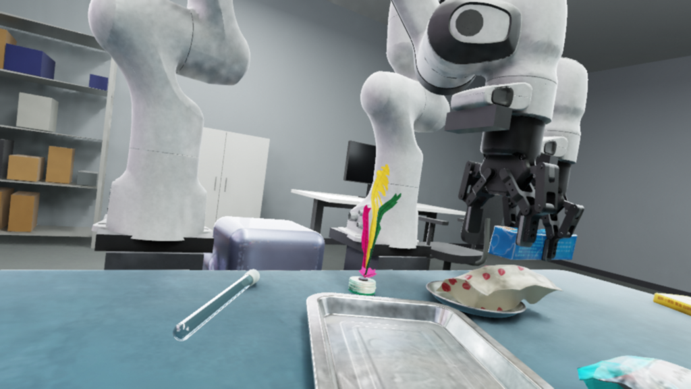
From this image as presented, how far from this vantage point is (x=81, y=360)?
0.881 ft

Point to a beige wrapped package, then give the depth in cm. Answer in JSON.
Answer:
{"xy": [522, 281], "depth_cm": 50.1}

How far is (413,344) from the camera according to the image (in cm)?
36.9

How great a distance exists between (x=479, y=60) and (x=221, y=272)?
1.465 ft

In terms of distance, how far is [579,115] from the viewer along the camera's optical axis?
0.627m

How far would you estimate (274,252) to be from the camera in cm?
76.3

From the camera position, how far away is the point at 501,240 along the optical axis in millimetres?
611

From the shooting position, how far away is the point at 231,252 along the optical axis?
734mm

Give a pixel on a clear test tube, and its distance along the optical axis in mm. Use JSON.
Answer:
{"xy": [203, 315], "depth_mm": 344}

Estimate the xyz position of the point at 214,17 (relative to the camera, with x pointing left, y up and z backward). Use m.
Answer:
(0.214, 0.290, -0.611)

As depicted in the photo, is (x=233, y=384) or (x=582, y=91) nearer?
(x=233, y=384)

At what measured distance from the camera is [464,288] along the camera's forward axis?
1.647ft

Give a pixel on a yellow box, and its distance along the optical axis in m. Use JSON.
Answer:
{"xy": [681, 307], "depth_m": 0.661}

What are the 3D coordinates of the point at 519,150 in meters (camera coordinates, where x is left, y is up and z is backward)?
(-0.218, 0.055, -0.468)

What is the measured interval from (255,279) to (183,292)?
0.088 metres

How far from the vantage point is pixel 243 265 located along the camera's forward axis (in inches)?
28.86

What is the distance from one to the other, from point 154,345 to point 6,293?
0.188 metres

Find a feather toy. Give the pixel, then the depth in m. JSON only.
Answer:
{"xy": [358, 287], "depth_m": 0.512}

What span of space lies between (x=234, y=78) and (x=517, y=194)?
520 mm

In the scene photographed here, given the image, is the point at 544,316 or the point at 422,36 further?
the point at 422,36

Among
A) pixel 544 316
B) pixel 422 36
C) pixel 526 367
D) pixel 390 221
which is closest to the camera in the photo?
pixel 526 367
